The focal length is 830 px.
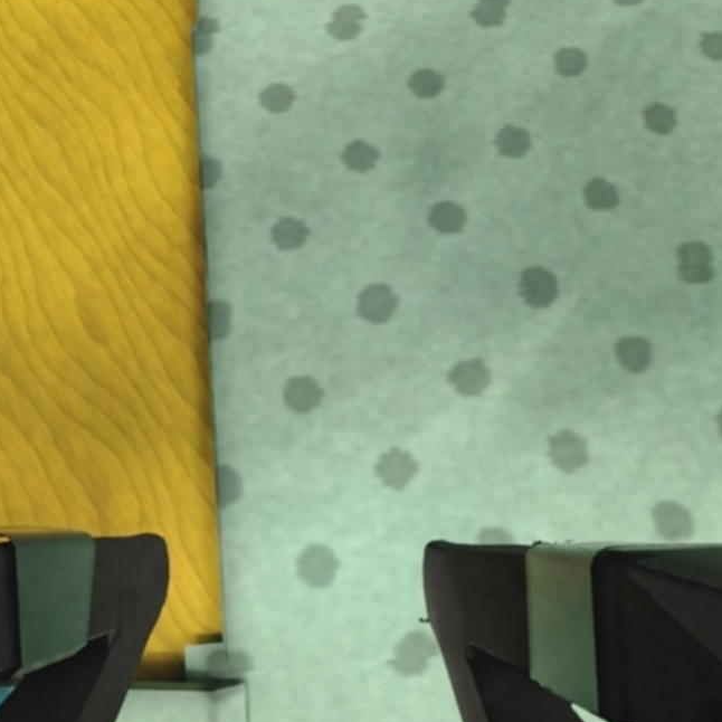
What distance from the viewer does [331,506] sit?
17.1 cm

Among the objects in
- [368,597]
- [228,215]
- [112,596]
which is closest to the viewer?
[112,596]

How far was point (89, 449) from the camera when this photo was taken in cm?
17.9

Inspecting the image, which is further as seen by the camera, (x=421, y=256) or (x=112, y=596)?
(x=421, y=256)

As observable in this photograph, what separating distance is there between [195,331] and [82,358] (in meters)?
0.026

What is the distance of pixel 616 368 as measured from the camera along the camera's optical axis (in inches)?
7.06

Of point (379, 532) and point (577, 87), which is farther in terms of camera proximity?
point (577, 87)

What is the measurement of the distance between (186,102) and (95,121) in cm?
2.2

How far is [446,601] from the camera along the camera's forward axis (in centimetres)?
11.5

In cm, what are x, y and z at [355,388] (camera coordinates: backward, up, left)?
(-17.8, -0.6, 0.1)

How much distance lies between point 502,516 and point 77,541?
10.1cm

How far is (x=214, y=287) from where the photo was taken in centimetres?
18.4

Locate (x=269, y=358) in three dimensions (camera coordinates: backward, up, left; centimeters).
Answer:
(-18.0, 0.1, 2.0)

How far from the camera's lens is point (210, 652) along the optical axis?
16.5 cm

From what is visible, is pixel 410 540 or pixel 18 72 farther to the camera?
pixel 18 72

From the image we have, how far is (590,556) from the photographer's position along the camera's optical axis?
61mm

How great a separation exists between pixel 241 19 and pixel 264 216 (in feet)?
0.177

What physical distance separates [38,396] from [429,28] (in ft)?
0.417

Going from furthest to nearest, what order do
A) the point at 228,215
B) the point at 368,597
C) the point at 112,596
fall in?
the point at 228,215, the point at 368,597, the point at 112,596

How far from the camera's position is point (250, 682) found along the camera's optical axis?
162 millimetres

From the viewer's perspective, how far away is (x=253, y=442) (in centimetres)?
17.5

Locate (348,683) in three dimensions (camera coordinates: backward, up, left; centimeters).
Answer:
(-16.2, -6.2, 0.2)

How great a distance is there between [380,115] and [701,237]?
7.9 cm
